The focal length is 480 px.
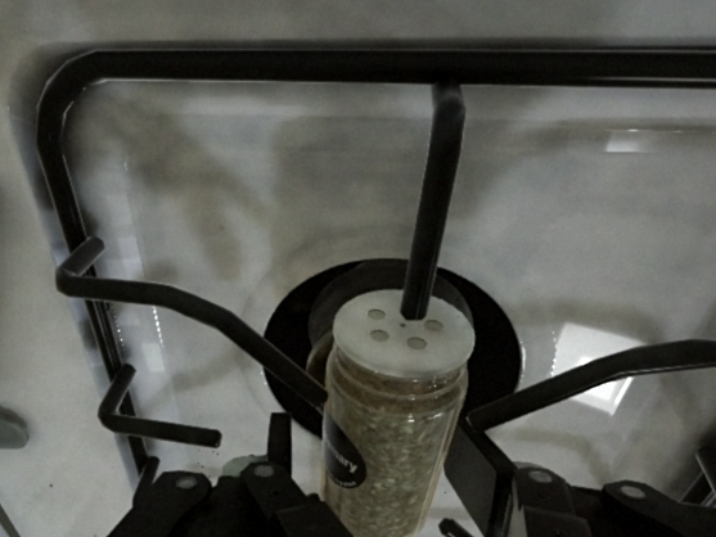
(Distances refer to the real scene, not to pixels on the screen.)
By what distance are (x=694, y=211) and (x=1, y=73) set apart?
20.1 centimetres

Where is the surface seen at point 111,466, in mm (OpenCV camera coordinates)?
(-124, 99, 209)

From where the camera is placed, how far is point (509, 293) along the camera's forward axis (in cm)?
17.7

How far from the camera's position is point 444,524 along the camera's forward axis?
0.546 ft

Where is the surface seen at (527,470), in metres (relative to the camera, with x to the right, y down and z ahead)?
(0.041, 0.053, 0.124)

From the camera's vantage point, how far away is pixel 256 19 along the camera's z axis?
123 mm

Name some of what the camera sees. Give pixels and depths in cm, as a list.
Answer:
- container (392,434): 13.3 cm
- black stove grate (453,72): 12.6 cm

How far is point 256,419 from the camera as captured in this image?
0.218 metres

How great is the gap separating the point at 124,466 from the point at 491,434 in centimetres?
17.2

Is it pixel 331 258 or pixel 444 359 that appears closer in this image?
pixel 444 359

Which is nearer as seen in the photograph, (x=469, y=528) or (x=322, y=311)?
(x=322, y=311)

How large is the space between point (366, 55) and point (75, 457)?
0.218 m

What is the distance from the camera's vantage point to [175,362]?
205mm

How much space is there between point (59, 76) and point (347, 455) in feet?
0.445

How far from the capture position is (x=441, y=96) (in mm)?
114

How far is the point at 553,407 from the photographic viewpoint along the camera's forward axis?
0.657ft

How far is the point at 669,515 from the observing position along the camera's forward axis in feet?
0.360

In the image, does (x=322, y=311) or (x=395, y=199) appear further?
(x=322, y=311)
